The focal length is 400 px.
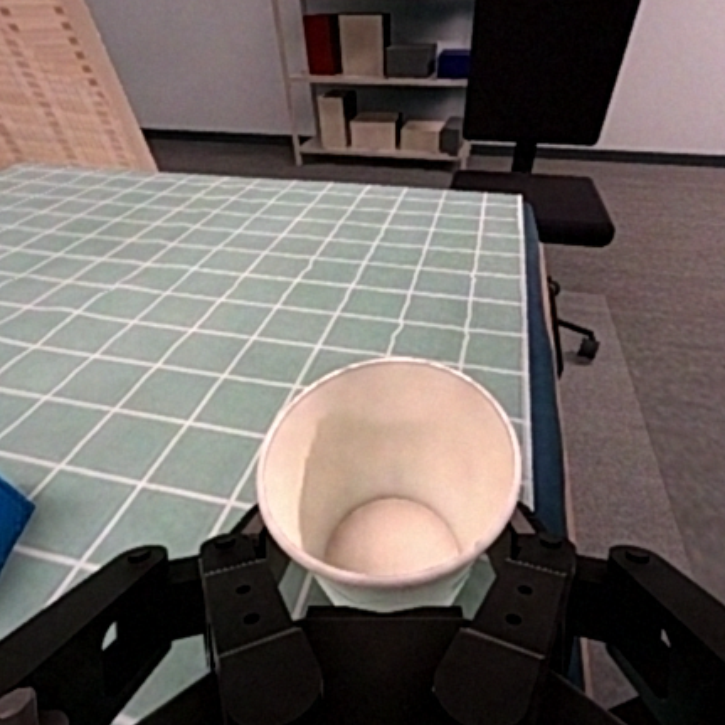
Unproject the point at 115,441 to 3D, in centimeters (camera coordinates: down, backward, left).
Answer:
(4.1, -22.7, 12.8)

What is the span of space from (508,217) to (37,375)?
0.416 metres

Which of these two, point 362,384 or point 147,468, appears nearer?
point 362,384

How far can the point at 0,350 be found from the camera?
0.293 m

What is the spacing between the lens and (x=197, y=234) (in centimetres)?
41.7

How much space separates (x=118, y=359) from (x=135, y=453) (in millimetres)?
88

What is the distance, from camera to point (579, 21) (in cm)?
105.1

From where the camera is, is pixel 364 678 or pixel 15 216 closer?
pixel 364 678

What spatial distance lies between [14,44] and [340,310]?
0.711 m

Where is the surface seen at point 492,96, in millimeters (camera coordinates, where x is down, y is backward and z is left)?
(-822, -1219, -415)

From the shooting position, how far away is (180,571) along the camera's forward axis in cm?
10.4

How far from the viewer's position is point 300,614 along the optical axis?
0.505 feet

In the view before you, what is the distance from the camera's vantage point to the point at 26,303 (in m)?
0.339

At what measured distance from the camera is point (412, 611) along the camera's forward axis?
0.079 metres

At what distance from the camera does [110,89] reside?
0.692 meters

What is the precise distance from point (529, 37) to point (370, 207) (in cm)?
109.6

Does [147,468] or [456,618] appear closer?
[456,618]
